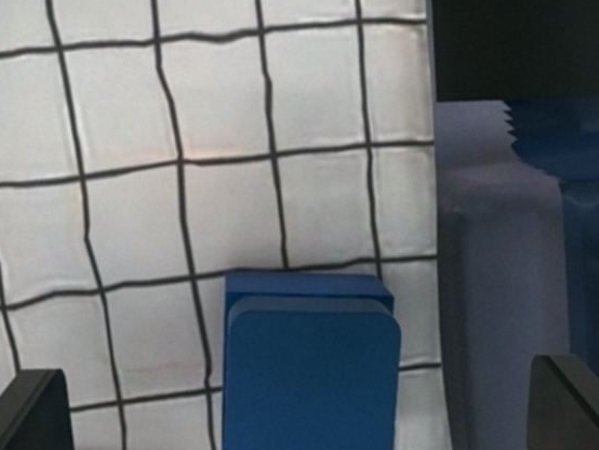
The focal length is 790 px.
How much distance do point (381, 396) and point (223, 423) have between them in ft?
0.198

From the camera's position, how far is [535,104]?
68.1 centimetres

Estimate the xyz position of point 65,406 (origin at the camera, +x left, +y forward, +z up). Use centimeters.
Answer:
(4.3, 14.2, -3.3)

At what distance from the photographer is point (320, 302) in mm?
276

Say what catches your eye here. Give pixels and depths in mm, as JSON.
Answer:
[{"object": "small blue block", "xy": [314, 332], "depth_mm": 263}]

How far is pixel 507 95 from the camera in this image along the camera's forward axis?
1.605 ft

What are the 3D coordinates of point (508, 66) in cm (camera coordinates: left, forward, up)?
(-12.5, 48.3, 9.4)

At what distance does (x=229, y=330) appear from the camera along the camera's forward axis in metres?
0.261

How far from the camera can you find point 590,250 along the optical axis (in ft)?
1.611

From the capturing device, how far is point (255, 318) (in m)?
0.261

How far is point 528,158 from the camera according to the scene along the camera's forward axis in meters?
0.647

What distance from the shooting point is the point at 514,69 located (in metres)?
0.475
